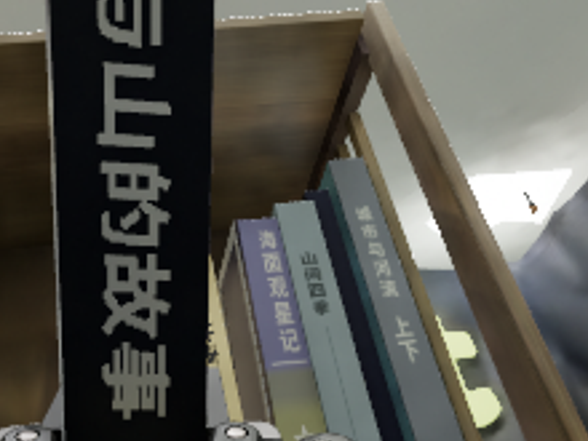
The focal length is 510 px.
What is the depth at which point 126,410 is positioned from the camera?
10.9cm

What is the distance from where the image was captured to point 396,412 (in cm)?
40.4

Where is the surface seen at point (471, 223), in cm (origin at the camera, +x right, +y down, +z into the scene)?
(11.5, 0.3, 37.6)

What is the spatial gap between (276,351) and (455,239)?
152 mm

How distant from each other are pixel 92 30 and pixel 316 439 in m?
0.098

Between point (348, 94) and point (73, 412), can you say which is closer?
point (73, 412)

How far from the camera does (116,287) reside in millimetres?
105

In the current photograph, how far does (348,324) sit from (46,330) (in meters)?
0.402

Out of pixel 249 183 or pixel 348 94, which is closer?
pixel 348 94

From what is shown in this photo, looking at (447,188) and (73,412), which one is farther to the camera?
(447,188)

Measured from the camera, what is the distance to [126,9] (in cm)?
10.0

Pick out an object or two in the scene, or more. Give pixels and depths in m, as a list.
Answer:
- light blue book [324,300]: 0.422 m
- grey book [431,404]: 0.393 m

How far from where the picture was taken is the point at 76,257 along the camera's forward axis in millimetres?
102

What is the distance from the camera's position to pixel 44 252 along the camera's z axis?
0.657m

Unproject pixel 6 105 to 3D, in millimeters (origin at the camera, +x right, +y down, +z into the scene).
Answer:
(-277, -112, 451)

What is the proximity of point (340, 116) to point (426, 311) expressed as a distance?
224 mm

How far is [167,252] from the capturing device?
10.8 cm

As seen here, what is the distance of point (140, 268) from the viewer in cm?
10.7
